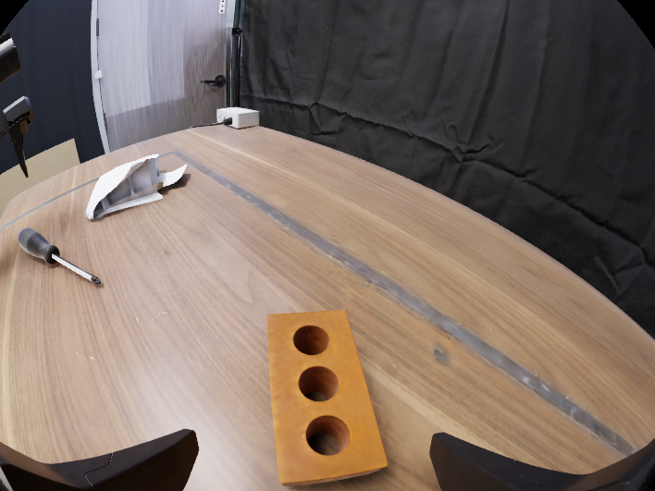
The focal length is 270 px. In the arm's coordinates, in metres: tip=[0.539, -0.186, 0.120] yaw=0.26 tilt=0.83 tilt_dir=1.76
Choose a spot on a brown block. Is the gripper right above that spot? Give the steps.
Brown block: pixel (322, 344)
Going straight down, the gripper lands at: (309, 463)
Error right in the picture: about 0.006 m
Error up in the picture: about 0.077 m
Picture right, in the arm's axes = (cos(yaw), sin(yaw)) = (cos(0.26), sin(0.26)) = (0.966, 0.257)
Picture up, in the arm's axes = (-sin(yaw), cos(yaw)) = (-0.257, 0.966)
Move = error right * picture right + error up * picture up = 0.006 * (0.966, 0.257) + 0.077 * (-0.257, 0.966) = (-0.014, 0.076) m
New position = tip + move = (0.539, -0.186) + (-0.014, 0.076) = (0.525, -0.110) m
Length of the move = sqrt((-0.014)^2 + 0.076^2) = 0.077 m
Lined up (within 0.02 m)? 0.077 >= 0.02, so no
